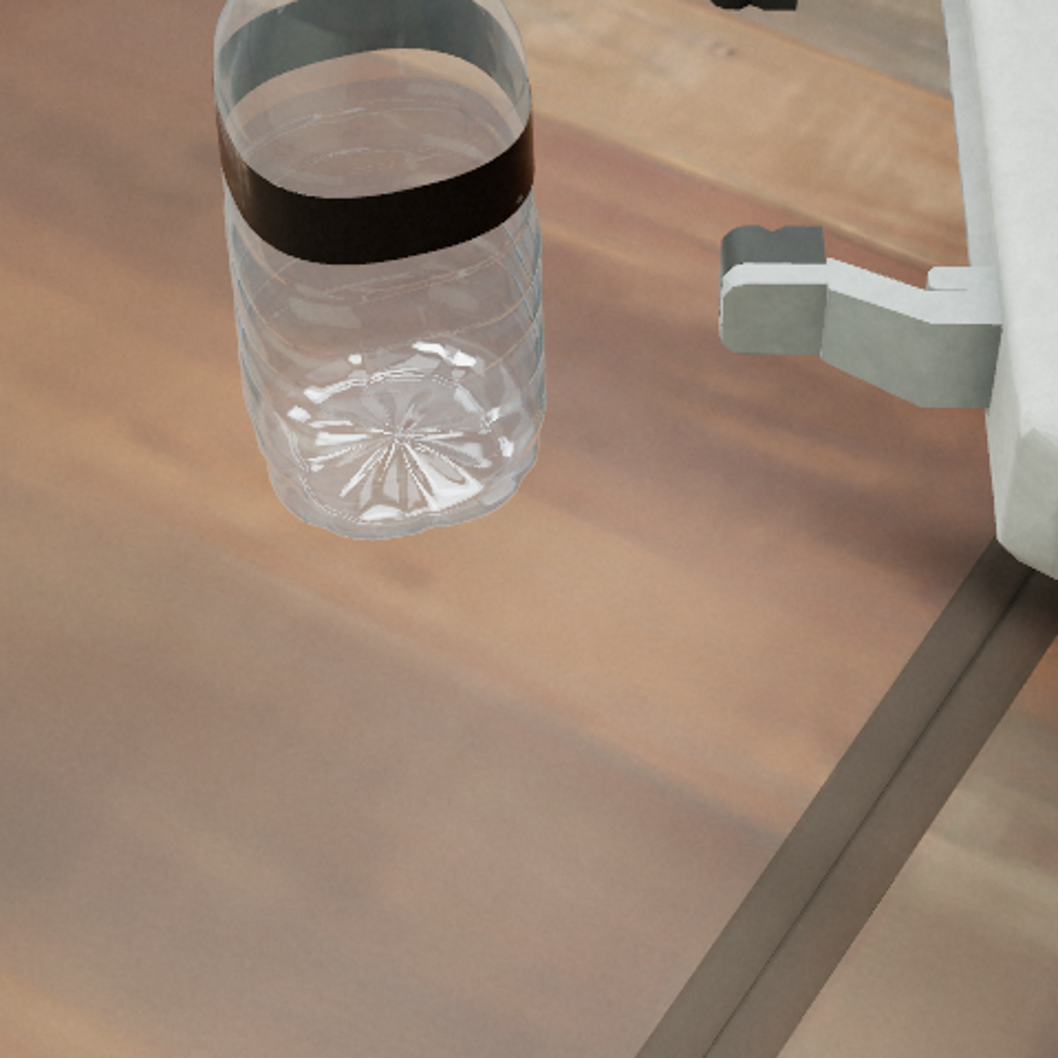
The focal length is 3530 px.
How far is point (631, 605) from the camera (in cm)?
69.5
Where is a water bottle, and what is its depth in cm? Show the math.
Location: (413, 234)
Edges: (231, 275), (541, 252)
Apparent span = √((541 − 231)² + (275 − 252)²) = 311 px
Actual span ≈ 5.9 cm
Depth = focal length × actual span / apparent span = 3530 × 5.9 / 311 = 67.0 cm
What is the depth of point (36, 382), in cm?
74.4
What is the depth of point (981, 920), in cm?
64.1
